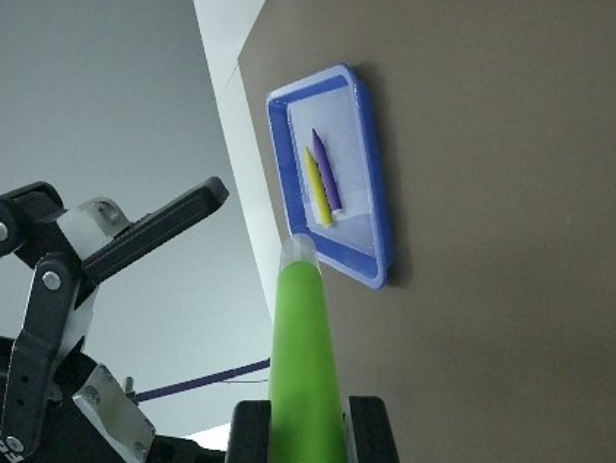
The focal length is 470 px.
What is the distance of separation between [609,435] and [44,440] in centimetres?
36.1

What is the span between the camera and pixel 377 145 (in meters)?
0.521

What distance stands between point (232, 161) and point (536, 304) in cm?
105.6

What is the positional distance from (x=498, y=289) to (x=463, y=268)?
0.049 meters

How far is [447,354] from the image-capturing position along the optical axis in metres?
0.488

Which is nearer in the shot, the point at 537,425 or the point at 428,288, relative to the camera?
the point at 537,425

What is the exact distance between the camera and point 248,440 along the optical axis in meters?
0.066

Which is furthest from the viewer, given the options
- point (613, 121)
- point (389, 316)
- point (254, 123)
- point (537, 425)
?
point (254, 123)

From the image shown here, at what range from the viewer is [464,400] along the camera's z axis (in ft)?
1.546

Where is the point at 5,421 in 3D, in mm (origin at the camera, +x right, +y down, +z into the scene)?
(-87, 54, 109)

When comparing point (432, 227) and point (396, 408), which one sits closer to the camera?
point (432, 227)

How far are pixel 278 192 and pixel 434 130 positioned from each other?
21.49 inches

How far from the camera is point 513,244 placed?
358 mm

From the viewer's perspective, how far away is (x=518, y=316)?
367 mm

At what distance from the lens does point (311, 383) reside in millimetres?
89

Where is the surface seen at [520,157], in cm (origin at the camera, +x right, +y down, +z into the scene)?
(15.9, -5.6, 32.7)

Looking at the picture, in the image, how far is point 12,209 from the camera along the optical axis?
100mm
